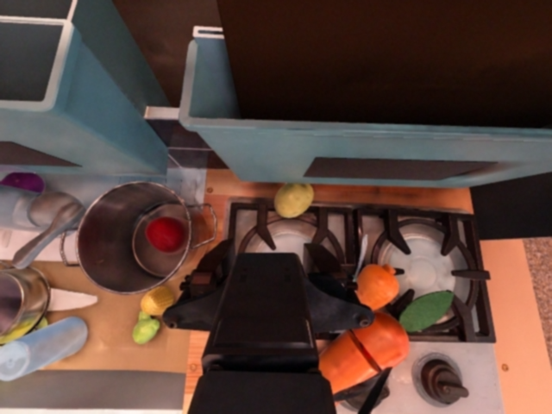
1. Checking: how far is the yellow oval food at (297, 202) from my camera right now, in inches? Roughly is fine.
8
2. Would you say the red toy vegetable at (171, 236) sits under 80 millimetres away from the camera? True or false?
false
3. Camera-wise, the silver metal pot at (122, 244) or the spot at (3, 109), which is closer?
spot at (3, 109)
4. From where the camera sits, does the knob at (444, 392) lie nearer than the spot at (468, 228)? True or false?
true
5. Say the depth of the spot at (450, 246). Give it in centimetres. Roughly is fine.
21
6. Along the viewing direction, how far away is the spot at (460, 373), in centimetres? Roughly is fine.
20
